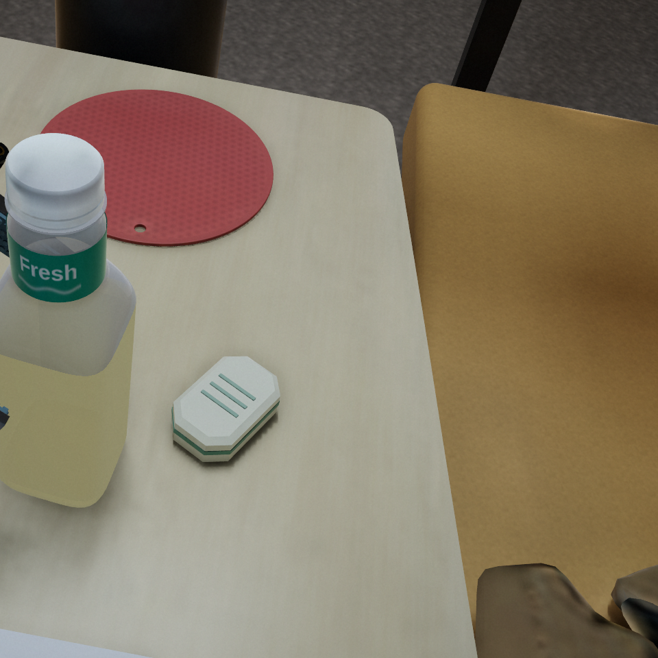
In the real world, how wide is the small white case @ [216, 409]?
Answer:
4.4 centimetres
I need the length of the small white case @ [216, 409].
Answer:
6.6 centimetres
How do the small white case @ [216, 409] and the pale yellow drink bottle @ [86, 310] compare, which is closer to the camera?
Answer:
The pale yellow drink bottle
